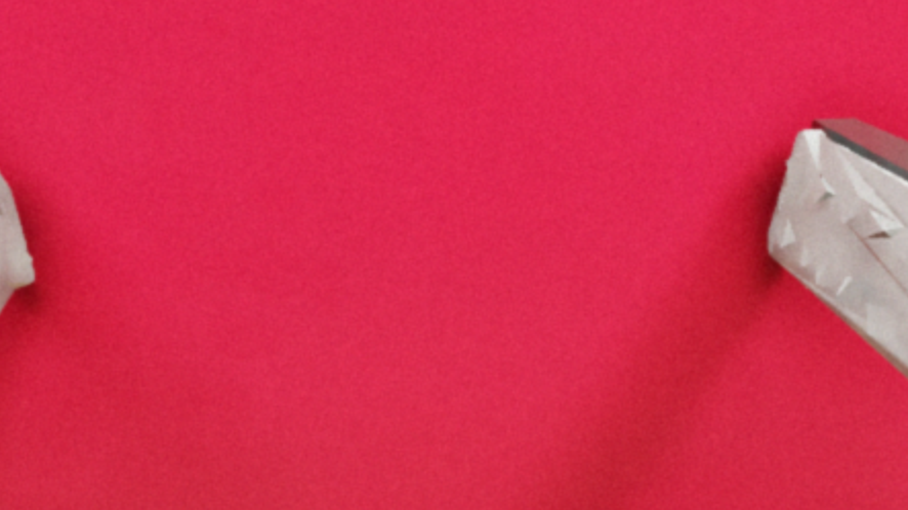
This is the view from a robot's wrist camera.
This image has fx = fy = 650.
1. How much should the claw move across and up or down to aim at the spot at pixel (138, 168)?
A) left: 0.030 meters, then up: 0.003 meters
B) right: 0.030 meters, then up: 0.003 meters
A
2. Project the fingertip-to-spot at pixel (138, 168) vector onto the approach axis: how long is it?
0.006 meters
